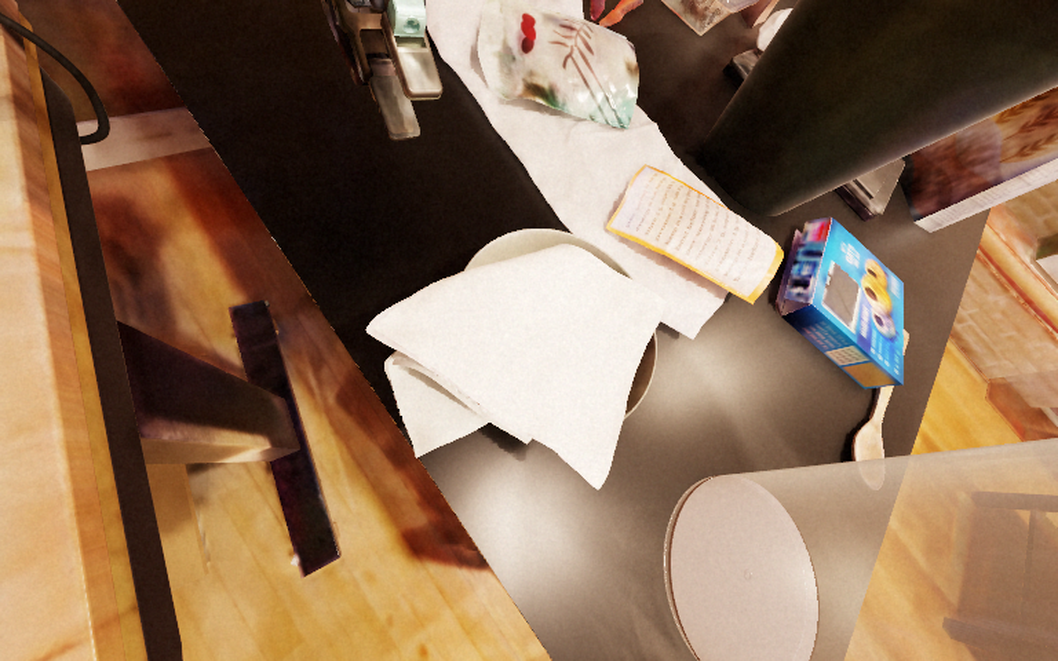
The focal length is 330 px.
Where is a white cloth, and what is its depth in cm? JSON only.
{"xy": [526, 358], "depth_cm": 20.5}
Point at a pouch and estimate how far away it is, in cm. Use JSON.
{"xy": [522, 36], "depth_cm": 39.9}
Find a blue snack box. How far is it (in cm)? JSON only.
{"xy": [846, 278], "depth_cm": 43.8}
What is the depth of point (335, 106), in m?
0.320
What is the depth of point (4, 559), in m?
0.172
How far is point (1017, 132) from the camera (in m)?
0.583
